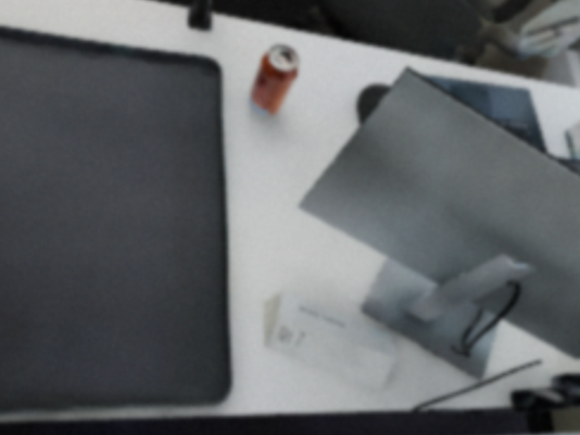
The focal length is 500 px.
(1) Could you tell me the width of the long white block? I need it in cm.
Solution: 9.8
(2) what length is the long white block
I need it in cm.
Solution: 22.6
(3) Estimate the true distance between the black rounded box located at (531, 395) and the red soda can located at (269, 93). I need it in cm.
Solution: 68.5
